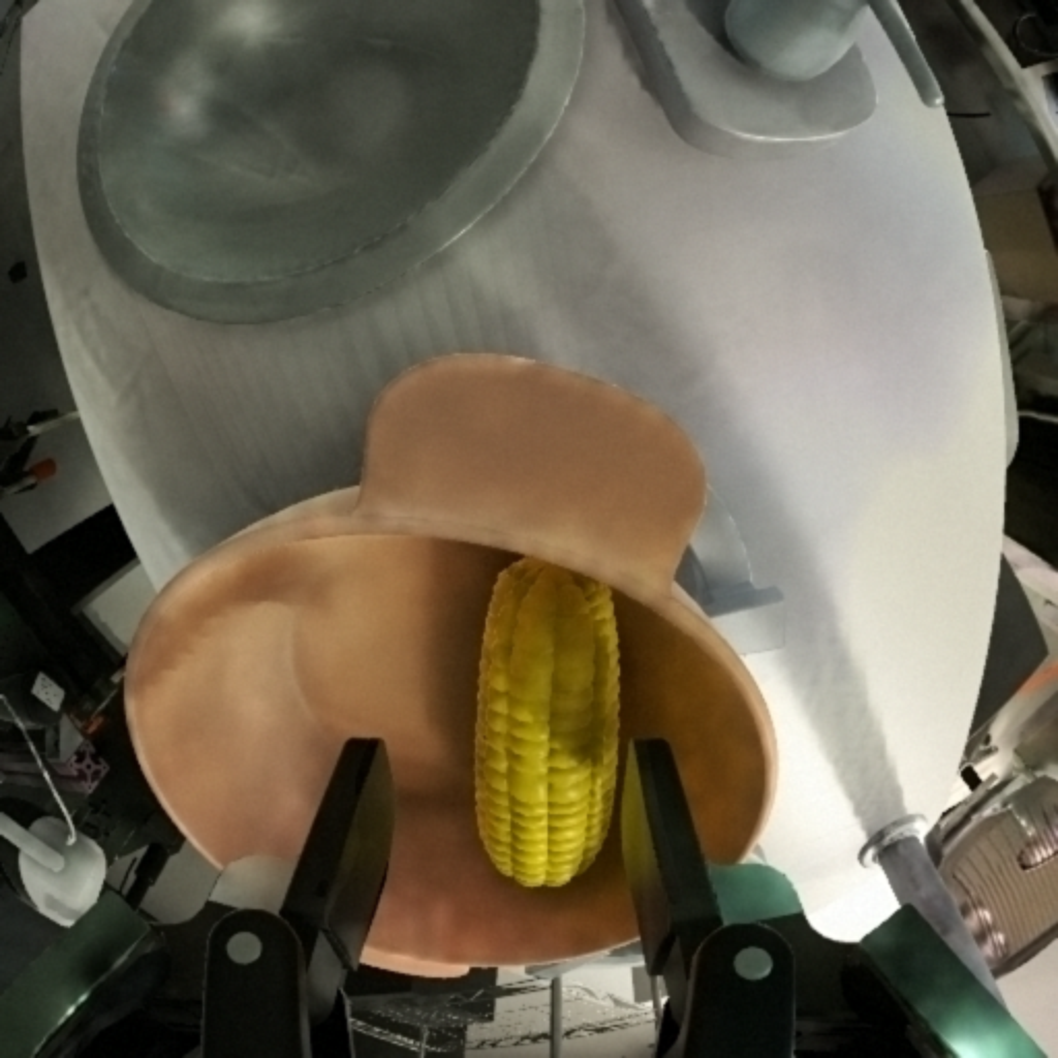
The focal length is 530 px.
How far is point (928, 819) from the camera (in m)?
0.200
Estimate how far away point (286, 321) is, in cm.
12.4
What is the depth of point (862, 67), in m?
0.080
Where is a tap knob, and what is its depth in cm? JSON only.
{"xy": [811, 52], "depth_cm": 6.8}
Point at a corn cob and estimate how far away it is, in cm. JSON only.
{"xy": [530, 707], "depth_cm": 8.9}
